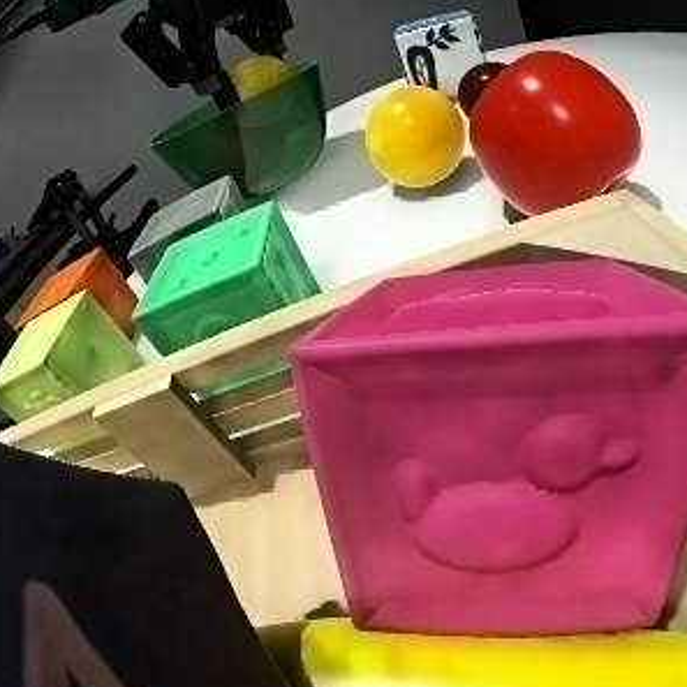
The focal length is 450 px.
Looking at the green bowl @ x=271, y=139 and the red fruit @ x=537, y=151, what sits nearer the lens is the red fruit.
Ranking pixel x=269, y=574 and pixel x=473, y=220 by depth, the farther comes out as pixel x=473, y=220.
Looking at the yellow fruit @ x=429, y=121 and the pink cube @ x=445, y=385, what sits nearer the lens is the pink cube.
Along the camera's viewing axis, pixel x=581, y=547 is 5.4cm out.
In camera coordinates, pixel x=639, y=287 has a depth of 6.0cm.
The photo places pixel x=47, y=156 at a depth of 121.9cm.
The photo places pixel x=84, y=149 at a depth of 123.9cm.
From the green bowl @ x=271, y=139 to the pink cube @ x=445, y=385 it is 28.6cm.
